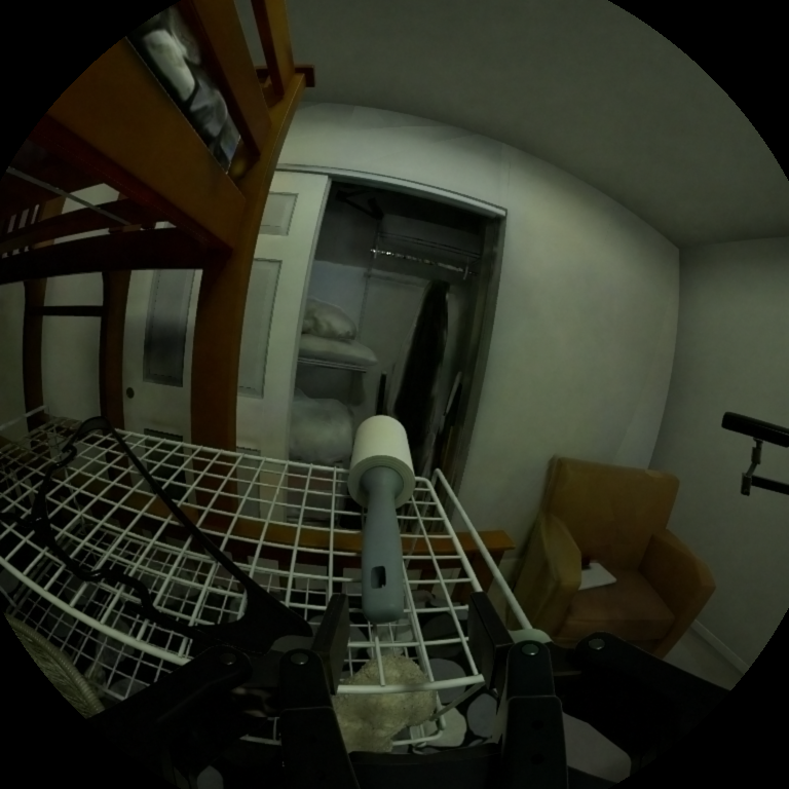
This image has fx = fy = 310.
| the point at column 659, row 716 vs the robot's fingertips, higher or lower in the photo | lower |
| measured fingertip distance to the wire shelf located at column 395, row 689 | 6.9 centimetres |
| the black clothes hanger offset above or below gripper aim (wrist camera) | 4.2 centimetres down |
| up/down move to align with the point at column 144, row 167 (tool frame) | 27.9 centimetres up |
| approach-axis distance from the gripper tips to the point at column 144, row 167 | 2.0 centimetres |
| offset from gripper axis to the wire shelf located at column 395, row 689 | 0.6 centimetres left / 6.8 centimetres down |
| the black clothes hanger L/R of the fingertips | left |
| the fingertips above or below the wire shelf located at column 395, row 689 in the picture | above |
